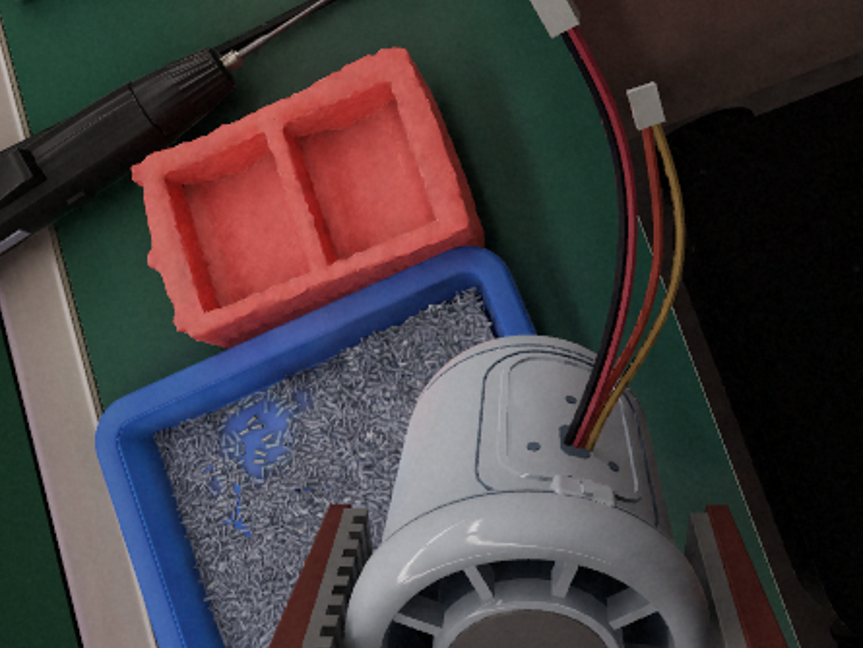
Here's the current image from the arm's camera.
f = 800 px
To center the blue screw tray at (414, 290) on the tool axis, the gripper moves 2.1 inches left and 2.3 inches down.
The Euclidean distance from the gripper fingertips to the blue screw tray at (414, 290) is 9.9 inches.
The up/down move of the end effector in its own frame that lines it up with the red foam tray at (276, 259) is 2.1 inches down.
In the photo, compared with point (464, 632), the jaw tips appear higher.
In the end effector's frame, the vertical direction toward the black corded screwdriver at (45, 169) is down.
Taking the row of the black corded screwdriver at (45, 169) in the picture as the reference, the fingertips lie below it.
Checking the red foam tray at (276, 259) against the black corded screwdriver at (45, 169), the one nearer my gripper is the red foam tray.
